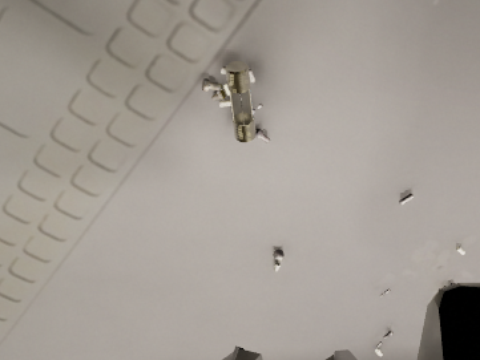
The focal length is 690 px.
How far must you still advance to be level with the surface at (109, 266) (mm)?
56 mm
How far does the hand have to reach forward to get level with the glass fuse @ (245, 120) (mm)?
54 mm
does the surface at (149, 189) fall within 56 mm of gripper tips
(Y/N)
N
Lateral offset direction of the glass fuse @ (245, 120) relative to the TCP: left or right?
left
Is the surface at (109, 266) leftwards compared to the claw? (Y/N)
Y
